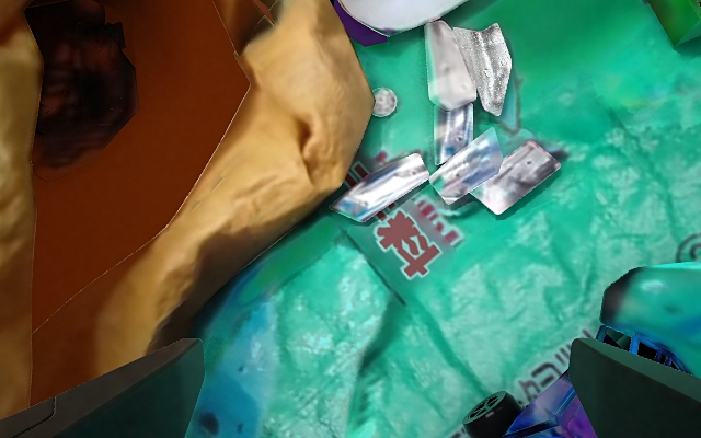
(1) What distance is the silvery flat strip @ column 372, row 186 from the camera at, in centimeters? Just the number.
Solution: 26.3
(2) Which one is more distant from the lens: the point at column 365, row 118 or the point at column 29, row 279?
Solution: point at column 365, row 118
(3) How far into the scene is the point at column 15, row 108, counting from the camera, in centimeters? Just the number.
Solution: 14.6
